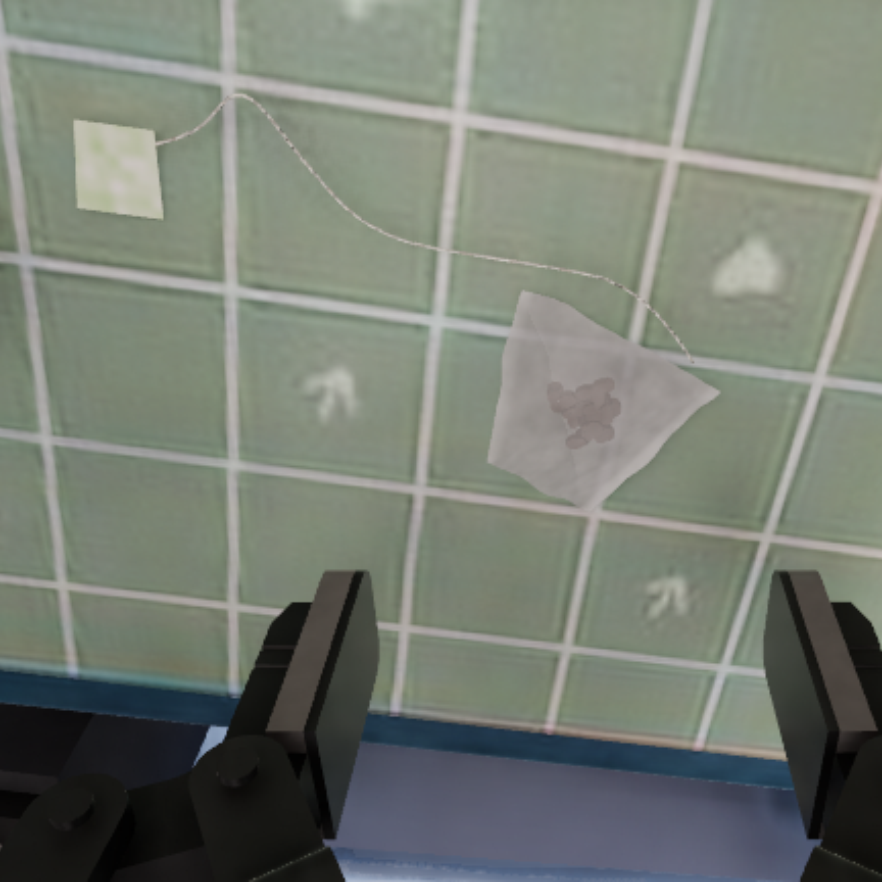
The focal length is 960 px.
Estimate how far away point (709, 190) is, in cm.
22.2
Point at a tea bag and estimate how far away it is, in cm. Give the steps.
Location: (556, 393)
Endpoints: (538, 489), (622, 339)
Apparent size = √((622 - 538)² + (489 - 339)²) = 172 px
True size ≈ 4.3 cm
Depth = focal length · true size / apparent size = 960 · 4.3 / 172 = 24.0 cm
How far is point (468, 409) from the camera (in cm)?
25.0
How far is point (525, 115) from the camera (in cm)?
21.3
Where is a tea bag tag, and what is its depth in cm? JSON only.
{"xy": [113, 166], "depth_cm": 21.8}
